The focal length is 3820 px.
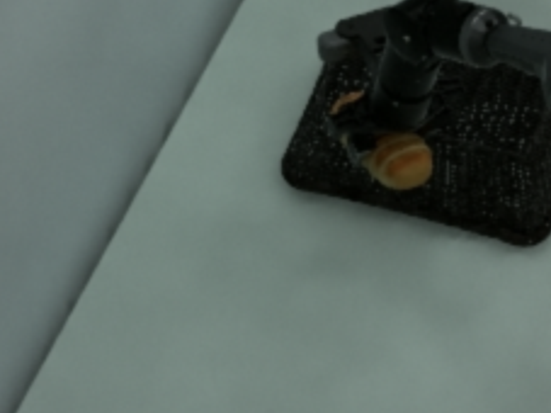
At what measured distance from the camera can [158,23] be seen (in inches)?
155.11

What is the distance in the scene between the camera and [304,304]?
390.2 cm

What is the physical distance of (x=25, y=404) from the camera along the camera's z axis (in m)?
3.831

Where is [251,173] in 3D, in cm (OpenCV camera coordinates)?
(-2.5, -3.4, 400.8)

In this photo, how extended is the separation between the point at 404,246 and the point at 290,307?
0.140 meters

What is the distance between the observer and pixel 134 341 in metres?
3.877

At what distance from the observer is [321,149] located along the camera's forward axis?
3959 mm

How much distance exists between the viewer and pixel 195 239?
3.956 metres

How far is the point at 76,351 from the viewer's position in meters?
3.871

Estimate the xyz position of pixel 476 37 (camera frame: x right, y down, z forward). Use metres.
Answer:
(0.188, -0.157, 3.561)

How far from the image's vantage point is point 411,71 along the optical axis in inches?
144.67

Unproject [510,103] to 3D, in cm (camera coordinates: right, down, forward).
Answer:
(24.2, -10.6, 393.2)

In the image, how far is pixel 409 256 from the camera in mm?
3937
